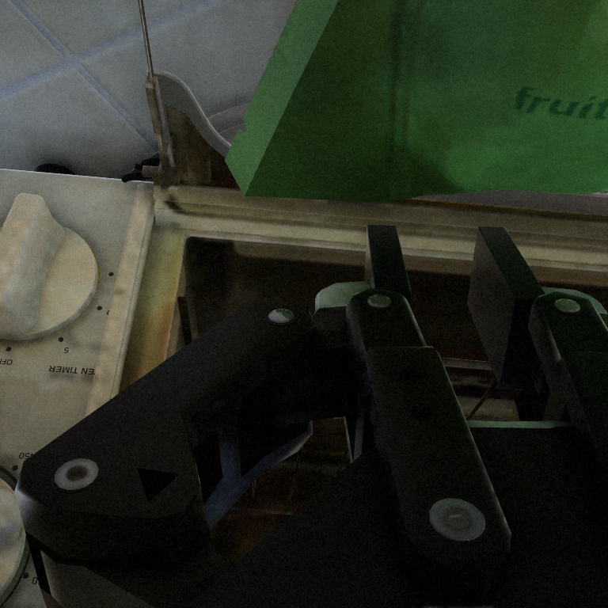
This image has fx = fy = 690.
between the oven rack at (465, 362) and the spot at pixel (249, 537) which is further from camera
1: the spot at pixel (249, 537)
2: the oven rack at (465, 362)
1: the spot at pixel (249, 537)
between the spot at pixel (518, 453) and the spot at pixel (125, 101) which is further from camera
1: the spot at pixel (518, 453)
2: the spot at pixel (125, 101)
2: the spot at pixel (125, 101)
between the spot at pixel (129, 93) and the spot at pixel (489, 340) which is further from camera
1: the spot at pixel (489, 340)
2: the spot at pixel (129, 93)
2: the spot at pixel (129, 93)
between the spot at pixel (303, 182) and the spot at pixel (351, 488) which is further from camera
1: the spot at pixel (303, 182)
2: the spot at pixel (351, 488)
1: the spot at pixel (303, 182)
